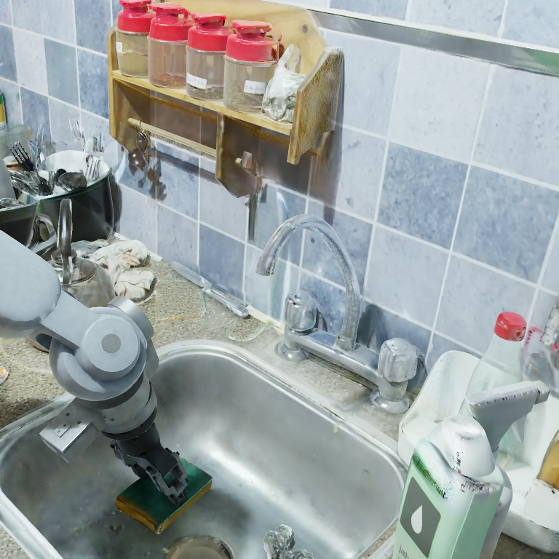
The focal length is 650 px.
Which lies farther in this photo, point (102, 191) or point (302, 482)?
point (102, 191)

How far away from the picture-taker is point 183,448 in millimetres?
989

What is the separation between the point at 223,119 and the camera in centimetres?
87.0

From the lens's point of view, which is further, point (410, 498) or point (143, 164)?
point (143, 164)

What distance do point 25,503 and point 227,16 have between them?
0.69m

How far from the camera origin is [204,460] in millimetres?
982

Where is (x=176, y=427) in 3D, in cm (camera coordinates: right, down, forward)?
(-15.6, 22.4, 99.0)

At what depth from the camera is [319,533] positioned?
34.53 inches

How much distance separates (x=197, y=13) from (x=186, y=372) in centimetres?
49.8

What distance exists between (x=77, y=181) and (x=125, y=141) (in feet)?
0.38

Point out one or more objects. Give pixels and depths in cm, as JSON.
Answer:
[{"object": "tap spout", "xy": [274, 246], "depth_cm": 68.6}, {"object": "tap knob", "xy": [392, 363], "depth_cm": 83.5}, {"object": "green soap bottle", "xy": [442, 504], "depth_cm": 45.1}]

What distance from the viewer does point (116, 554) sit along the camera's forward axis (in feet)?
2.73

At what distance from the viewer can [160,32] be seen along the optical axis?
2.945 ft

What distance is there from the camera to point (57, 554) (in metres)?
0.65

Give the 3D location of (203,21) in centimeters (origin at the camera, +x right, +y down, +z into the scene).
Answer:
(-9.7, -33.0, 83.7)

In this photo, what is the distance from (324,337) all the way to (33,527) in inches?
17.49

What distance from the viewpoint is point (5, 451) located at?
76.3cm

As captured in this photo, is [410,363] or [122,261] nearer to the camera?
[410,363]
